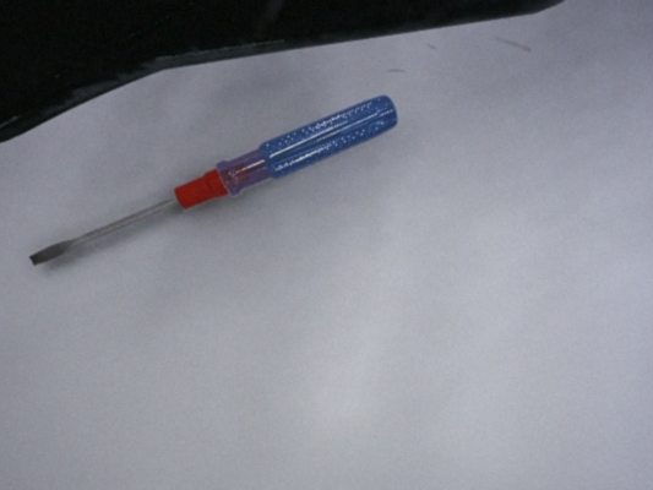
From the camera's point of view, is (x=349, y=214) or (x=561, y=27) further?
(x=561, y=27)

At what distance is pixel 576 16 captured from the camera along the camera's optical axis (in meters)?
0.16

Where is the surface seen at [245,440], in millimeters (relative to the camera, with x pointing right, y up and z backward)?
(-25, -62, -122)

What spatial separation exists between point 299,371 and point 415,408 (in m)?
0.04

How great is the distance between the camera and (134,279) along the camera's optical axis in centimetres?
13.5

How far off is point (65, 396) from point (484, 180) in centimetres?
16.3

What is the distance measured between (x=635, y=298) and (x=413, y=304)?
0.275 ft

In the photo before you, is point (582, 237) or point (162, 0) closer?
point (162, 0)

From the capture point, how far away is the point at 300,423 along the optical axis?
123 mm

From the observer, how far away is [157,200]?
0.14 meters

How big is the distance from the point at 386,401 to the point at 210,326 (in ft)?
0.21

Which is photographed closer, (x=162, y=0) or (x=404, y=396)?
(x=162, y=0)

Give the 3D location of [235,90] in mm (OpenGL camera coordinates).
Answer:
(-36, 62, -154)

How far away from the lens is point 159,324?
131mm

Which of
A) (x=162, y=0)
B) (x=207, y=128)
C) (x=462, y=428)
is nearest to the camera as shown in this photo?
(x=162, y=0)

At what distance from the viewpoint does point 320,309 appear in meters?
0.13

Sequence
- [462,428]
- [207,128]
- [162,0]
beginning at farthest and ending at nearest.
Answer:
[207,128] → [462,428] → [162,0]

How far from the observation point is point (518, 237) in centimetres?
13.9

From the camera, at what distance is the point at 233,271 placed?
13.6 cm

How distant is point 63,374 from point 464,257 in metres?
0.14

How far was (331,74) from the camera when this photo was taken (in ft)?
0.51

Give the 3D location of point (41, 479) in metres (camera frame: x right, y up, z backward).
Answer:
(-0.086, -0.071, -0.120)

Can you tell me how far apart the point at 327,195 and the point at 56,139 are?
0.10 meters
